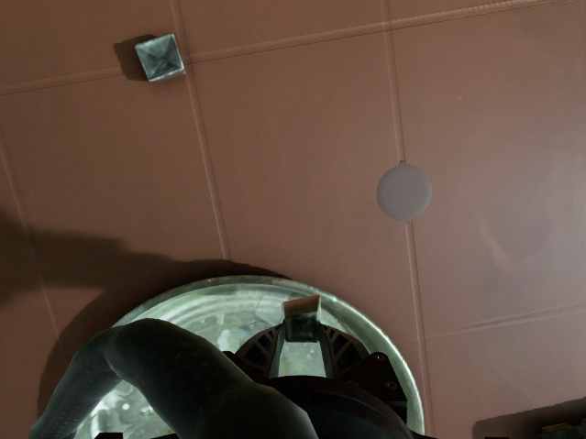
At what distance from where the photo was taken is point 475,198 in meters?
0.258

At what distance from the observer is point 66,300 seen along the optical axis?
0.842 feet

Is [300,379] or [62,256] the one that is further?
[62,256]

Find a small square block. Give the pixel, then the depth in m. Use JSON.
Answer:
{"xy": [294, 315], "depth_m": 0.198}

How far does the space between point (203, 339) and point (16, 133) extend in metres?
0.283

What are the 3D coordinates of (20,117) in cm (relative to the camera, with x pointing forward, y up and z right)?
(23.4, 7.5, -19.9)

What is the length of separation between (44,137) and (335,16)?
9.12 inches

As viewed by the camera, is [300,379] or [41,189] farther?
[41,189]

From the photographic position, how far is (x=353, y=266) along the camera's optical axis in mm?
263

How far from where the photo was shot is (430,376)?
28.2 cm

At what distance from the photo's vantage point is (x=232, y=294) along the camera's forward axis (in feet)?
0.853

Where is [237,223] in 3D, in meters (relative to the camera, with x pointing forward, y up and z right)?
(0.253, -0.003, -0.044)

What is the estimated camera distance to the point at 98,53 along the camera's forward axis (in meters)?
0.229

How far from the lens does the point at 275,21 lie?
0.231m

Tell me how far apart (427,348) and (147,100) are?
304 millimetres

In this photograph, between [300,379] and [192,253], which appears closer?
[300,379]

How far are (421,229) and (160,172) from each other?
211mm

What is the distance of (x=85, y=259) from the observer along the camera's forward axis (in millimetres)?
252
